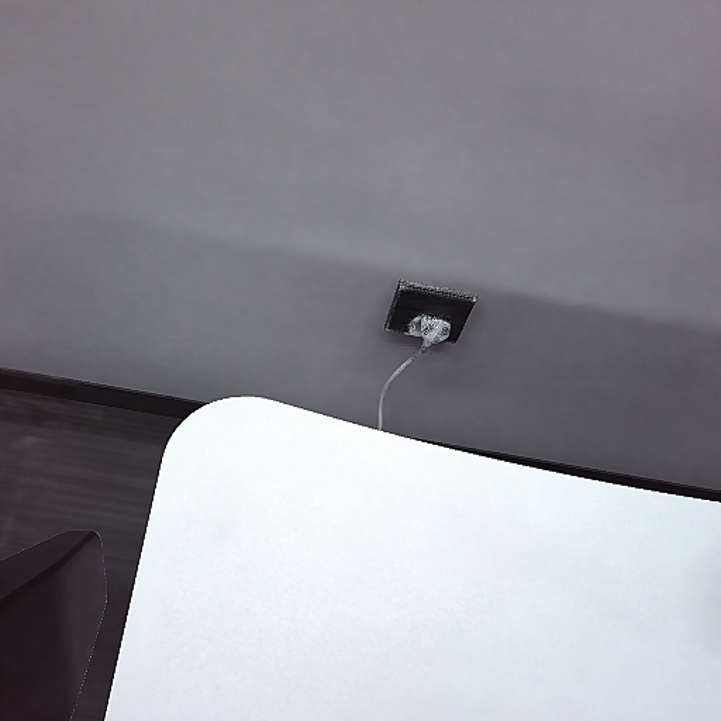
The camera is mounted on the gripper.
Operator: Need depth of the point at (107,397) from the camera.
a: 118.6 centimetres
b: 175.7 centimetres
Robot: a
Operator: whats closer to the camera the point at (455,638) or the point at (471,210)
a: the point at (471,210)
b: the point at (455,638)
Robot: b
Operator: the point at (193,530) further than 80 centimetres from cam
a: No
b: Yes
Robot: a
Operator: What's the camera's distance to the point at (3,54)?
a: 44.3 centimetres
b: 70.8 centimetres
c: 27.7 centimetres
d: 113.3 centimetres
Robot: b
